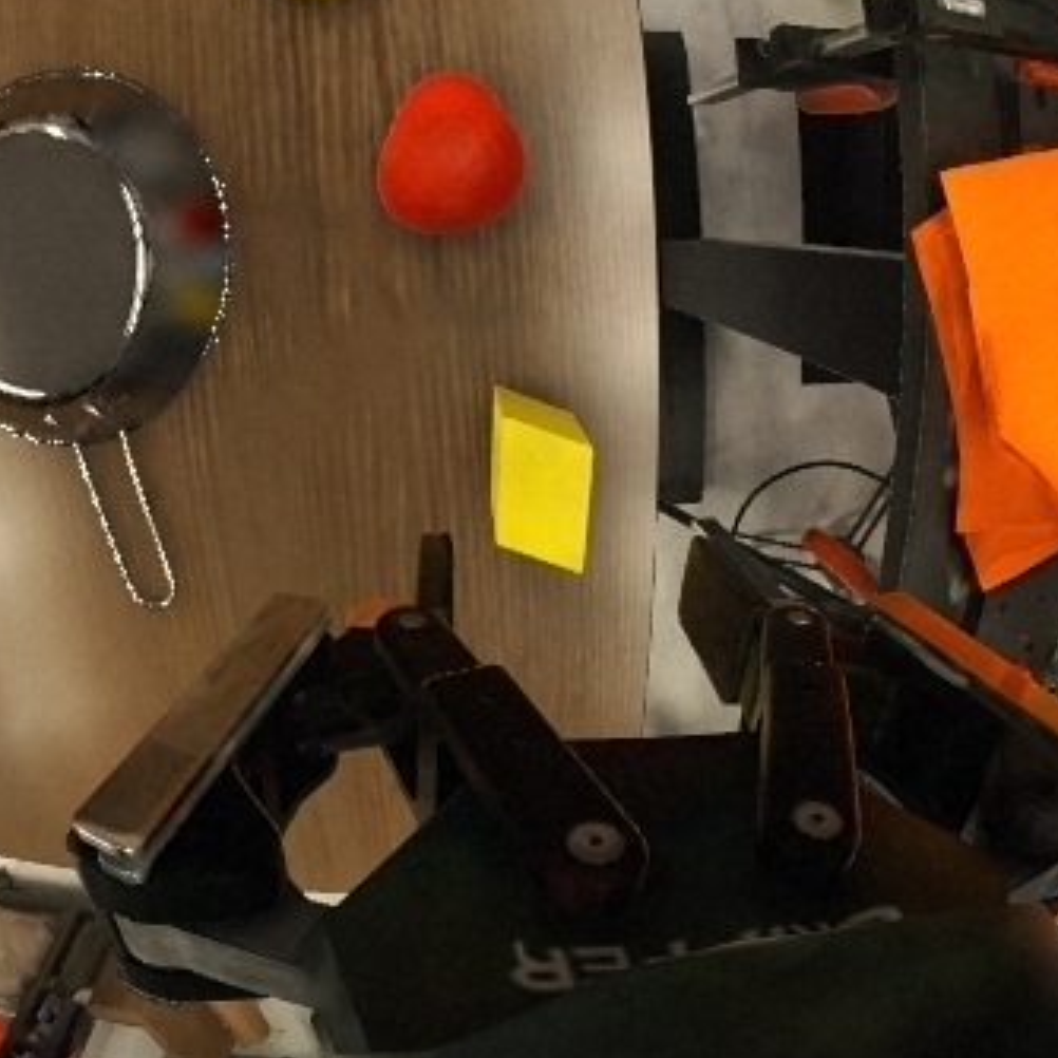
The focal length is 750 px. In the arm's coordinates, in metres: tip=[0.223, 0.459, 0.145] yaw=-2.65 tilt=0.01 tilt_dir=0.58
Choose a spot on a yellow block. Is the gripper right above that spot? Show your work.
Yellow block: at (530, 467)
Where the gripper would land: (546, 497)
Error right in the picture ≈ -0.005 m
Error up in the picture ≈ 0.010 m
Picture right, in the arm's axes = (cos(yaw), sin(yaw)) = (cos(-2.65), sin(-2.65)) = (-0.882, -0.472)
Picture up, in the arm's axes = (-sin(yaw), cos(yaw)) = (0.472, -0.882)
Move = error right × picture right + error up × picture up = -0.005 × (-0.882, -0.472) + 0.010 × (0.472, -0.882) = (0.009, -0.006) m
New position = tip + move = (0.223, 0.459) + (0.009, -0.006) = (0.232, 0.453) m
Length of the move = √(0.009² + (-0.006)²) = 0.011 m
Lined up (within 0.02 m)? 0.011 < 0.02, so yes
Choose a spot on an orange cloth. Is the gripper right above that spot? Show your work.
Orange cloth: at (1040, 334)
Where the gripper would land: (546, 497)
Error right in the picture ≈ 0.178 m
Error up in the picture ≈ 0.060 m
Picture right, in the arm's axes = (cos(yaw), sin(yaw)) = (cos(-2.65), sin(-2.65)) = (-0.882, -0.472)
Picture up, in the arm's axes = (-sin(yaw), cos(yaw)) = (0.472, -0.882)
Move = error right × picture right + error up × picture up = 0.178 × (-0.882, -0.472) + 0.060 × (0.472, -0.882) = (-0.129, -0.137) m
New position = tip + move = (0.223, 0.459) + (-0.129, -0.137) = (0.094, 0.322) m
Length of the move = √((-0.129)² + (-0.137)²) = 0.188 m
Lined up (within 0.02 m)? 0.188 ≥ 0.02, so no
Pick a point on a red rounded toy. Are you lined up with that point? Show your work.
Red rounded toy: at (476, 166)
Where the gripper would land: (546, 497)
Error right in the picture ≈ -0.022 m
Error up in the picture ≈ 0.091 m
Picture right, in the arm's axes = (cos(yaw), sin(yaw)) = (cos(-2.65), sin(-2.65)) = (-0.882, -0.472)
Picture up, in the arm's axes = (-sin(yaw), cos(yaw)) = (0.472, -0.882)
Move = error right × picture right + error up × picture up = -0.022 × (-0.882, -0.472) + 0.091 × (0.472, -0.882) = (0.062, -0.070) m
New position = tip + move = (0.223, 0.459) + (0.062, -0.070) = (0.285, 0.389) m
Length of the move = √(0.062² + (-0.070)²) = 0.094 m
Lined up (within 0.02 m)? 0.094 ≥ 0.02, so no
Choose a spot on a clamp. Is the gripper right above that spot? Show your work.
Clamp: at (841, 58)
Where the gripper would land: (546, 497)
Error right in the picture ≈ 0.125 m
Error up in the picture ≈ 0.157 m
Picture right, in the arm's axes = (cos(yaw), sin(yaw)) = (cos(-2.65), sin(-2.65)) = (-0.882, -0.472)
Picture up, in the arm's axes = (-sin(yaw), cos(yaw)) = (0.472, -0.882)
Move = error right × picture right + error up × picture up = 0.125 × (-0.882, -0.472) + 0.157 × (0.472, -0.882) = (-0.036, -0.197) m
New position = tip + move = (0.223, 0.459) + (-0.036, -0.197) = (0.187, 0.262) m
Length of the move = √((-0.036)² + (-0.197)²) = 0.200 m
Lined up (within 0.02 m)? 0.200 ≥ 0.02, so no
